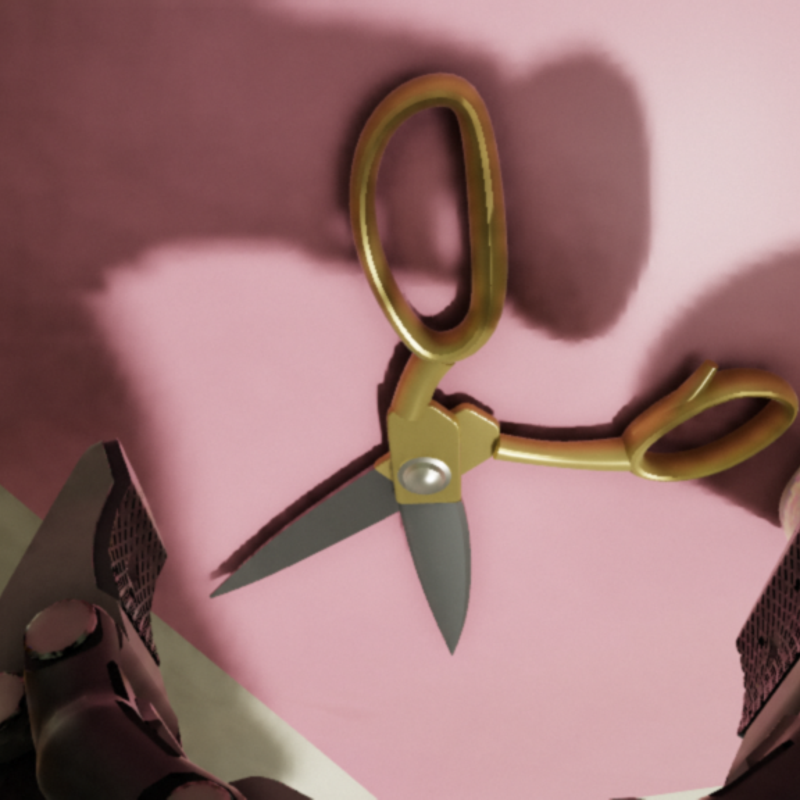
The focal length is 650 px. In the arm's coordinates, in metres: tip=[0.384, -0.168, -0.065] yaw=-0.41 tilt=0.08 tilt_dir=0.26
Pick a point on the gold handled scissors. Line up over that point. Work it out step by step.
Gold handled scissors: pixel (415, 485)
Spot straight below the gripper: (466, 345)
Gap right in the picture ≈ -0.014 m
Gap up in the picture ≈ -0.045 m
Picture right, in the arm's axes = (cos(yaw), sin(yaw)) = (cos(-0.41), sin(-0.41)) = (0.917, -0.399)
Picture up, in the arm's axes = (-sin(yaw), cos(yaw)) = (0.399, 0.917)
Move = gap right * picture right + gap up * picture up = -0.014 * (0.917, -0.399) + (-0.045) * (0.399, 0.917) = (-0.031, -0.036) m
New position = tip + move = (0.384, -0.168) + (-0.031, -0.036) = (0.353, -0.204) m
Distance to move = sqrt((-0.031)^2 + (-0.036)^2) = 0.048 m
Lined up to begin with (within 0.02 m)? 0.048 >= 0.02, so no
